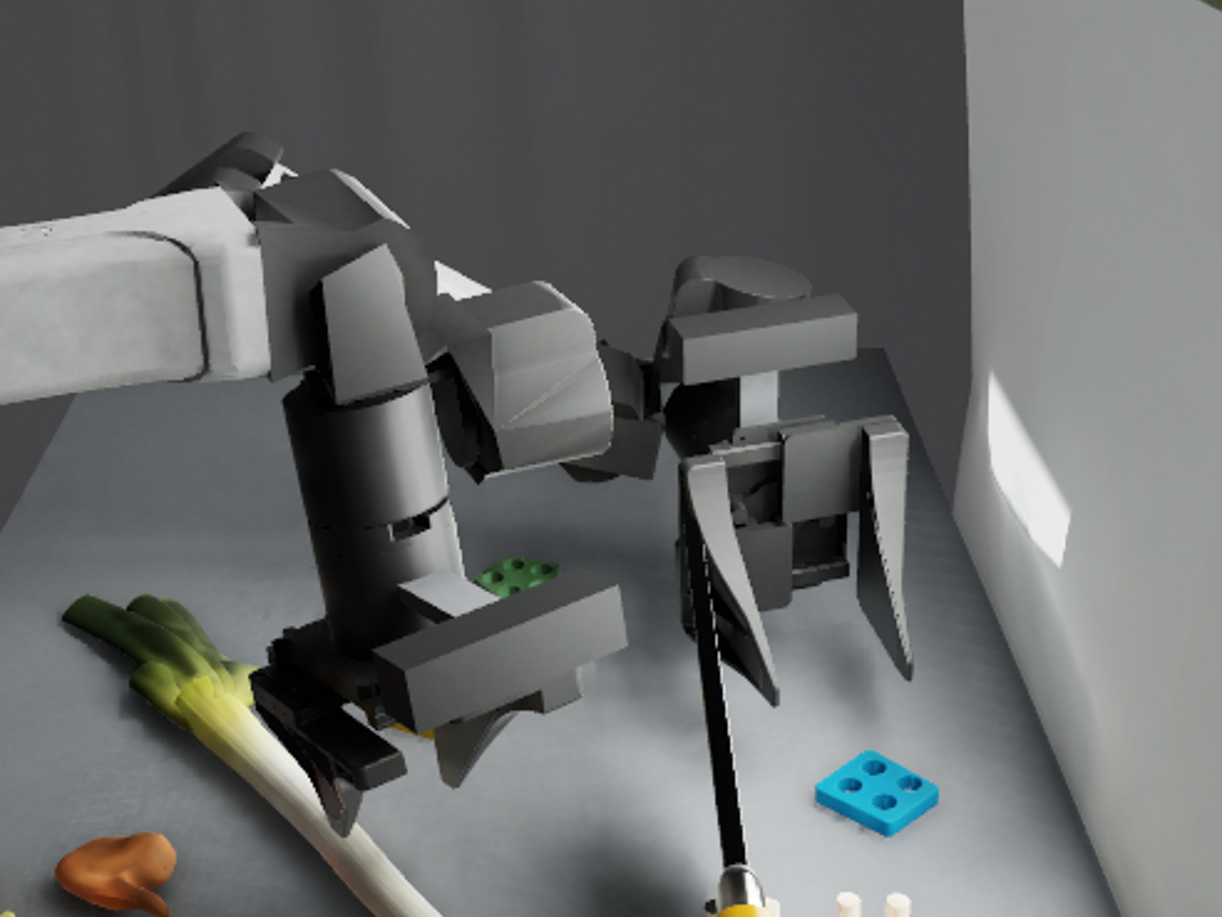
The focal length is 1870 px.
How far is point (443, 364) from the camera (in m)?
0.719
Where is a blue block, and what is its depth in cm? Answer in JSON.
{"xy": [910, 798], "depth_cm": 87.2}
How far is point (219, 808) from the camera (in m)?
0.911
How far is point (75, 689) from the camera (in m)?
1.014
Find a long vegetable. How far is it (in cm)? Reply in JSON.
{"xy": [214, 684], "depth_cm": 95.9}
